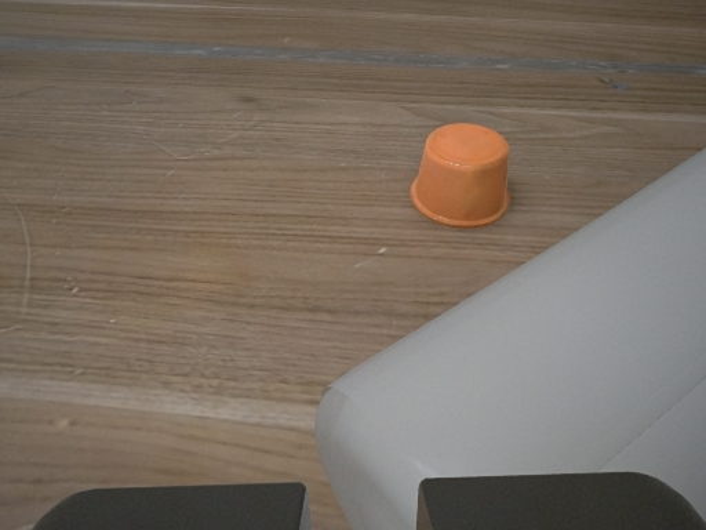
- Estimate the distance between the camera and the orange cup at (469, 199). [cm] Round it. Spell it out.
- Thirty-four centimetres.
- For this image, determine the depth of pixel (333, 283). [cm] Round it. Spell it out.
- Thirty-two centimetres.
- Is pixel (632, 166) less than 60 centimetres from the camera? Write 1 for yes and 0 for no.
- 1
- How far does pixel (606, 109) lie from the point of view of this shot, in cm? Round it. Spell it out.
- Forty-five centimetres.
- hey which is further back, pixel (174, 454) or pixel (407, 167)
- Pixel (407, 167).
